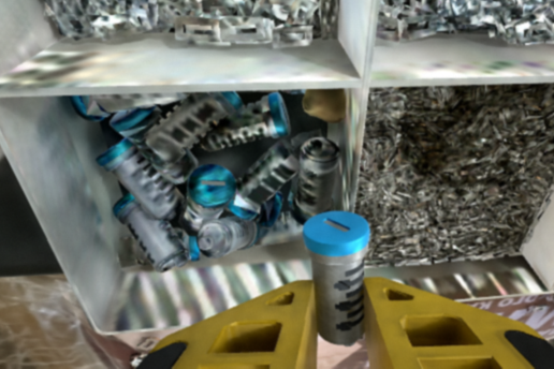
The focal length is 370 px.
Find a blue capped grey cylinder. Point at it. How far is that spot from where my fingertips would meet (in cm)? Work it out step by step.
Where the fingertips would meet: at (339, 295), depth: about 9.3 cm
Blue capped grey cylinder: at (325, 242), depth: about 7.8 cm
Forward = object depth - fingertip depth = 7.8 - 9.3 = -1.5 cm
Right of the fingertips: about -0.4 cm
Down from the fingertips: about -1.7 cm
Straight-line distance = sqrt(forward^2 + right^2 + down^2) = sqrt((-1.5)^2 + (-0.4)^2 + (-1.7)^2) = 2.3 cm
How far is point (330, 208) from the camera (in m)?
0.13
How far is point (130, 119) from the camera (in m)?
0.11
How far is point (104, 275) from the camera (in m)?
0.13
